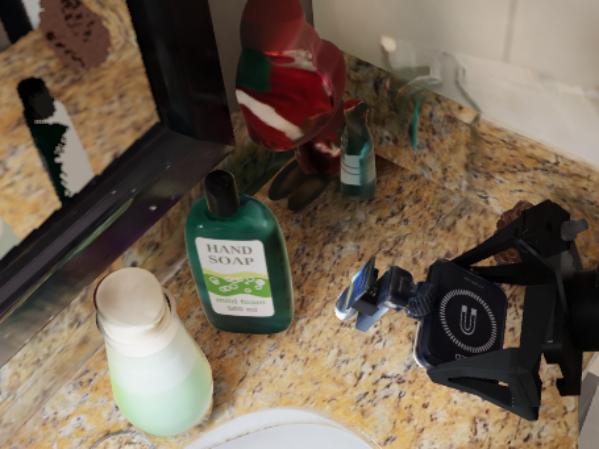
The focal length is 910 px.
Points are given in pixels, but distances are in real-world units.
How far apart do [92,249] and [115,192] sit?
0.155ft

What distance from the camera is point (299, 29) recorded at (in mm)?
752

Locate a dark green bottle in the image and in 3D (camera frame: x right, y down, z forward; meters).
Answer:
[248,241], at (-0.038, 0.014, 0.712)

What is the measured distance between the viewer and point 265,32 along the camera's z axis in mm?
731

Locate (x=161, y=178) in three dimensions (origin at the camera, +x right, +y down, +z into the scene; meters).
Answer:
(-0.109, -0.036, 0.755)

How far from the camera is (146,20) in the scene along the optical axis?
689mm

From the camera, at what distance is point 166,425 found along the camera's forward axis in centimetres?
71.6

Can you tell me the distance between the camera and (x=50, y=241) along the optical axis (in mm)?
701

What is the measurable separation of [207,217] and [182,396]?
138 mm

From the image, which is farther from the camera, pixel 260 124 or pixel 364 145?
pixel 364 145

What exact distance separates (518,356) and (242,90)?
345mm

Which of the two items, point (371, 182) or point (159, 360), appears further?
point (371, 182)

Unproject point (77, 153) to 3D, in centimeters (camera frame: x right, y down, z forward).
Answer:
(-16.0, -5.0, 69.7)

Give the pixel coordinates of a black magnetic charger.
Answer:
(456, 317)

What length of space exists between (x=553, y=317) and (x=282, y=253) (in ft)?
0.786

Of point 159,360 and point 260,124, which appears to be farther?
point 260,124

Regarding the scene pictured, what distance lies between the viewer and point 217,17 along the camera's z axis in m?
0.780

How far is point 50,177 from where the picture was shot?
685mm

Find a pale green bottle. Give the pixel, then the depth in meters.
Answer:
(163,418), 0.708 meters

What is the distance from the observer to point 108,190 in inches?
28.78
